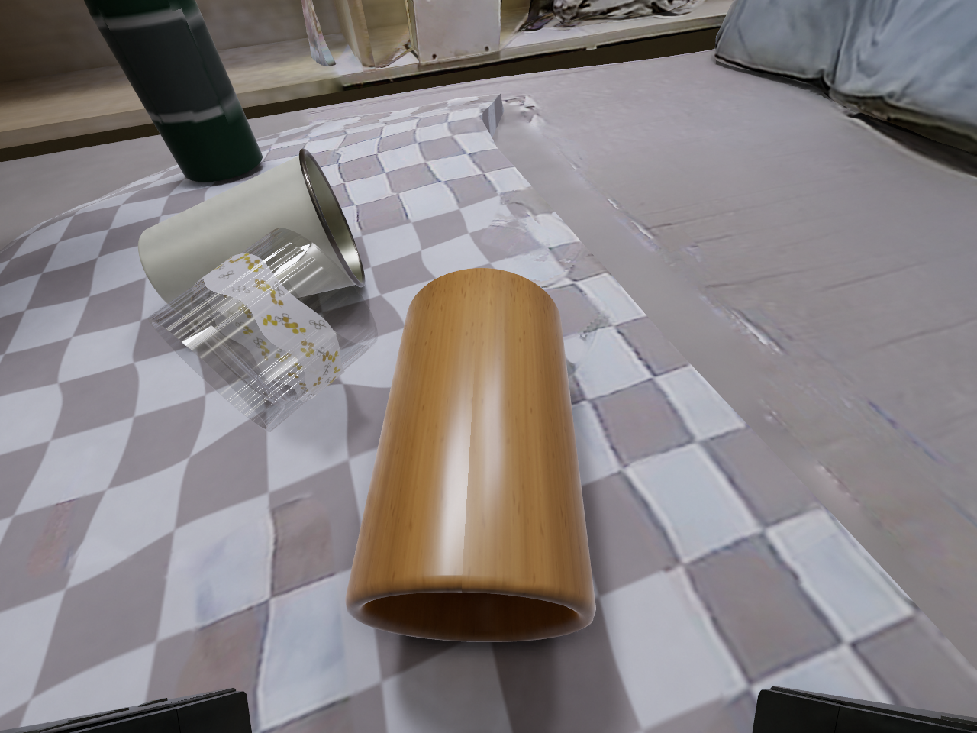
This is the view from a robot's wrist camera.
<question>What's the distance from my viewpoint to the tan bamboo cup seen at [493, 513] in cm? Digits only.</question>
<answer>11.0</answer>
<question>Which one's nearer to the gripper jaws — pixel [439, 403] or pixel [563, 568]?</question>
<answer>pixel [563, 568]</answer>
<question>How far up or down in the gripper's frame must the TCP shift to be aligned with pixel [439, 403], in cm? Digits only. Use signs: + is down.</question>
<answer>-3.0</answer>
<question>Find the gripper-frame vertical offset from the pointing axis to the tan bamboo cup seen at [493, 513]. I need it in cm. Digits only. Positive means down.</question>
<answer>-0.9</answer>
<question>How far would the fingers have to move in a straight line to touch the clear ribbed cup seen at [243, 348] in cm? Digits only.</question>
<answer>15.2</answer>
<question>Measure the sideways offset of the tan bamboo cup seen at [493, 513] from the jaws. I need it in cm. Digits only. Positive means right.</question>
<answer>-0.1</answer>
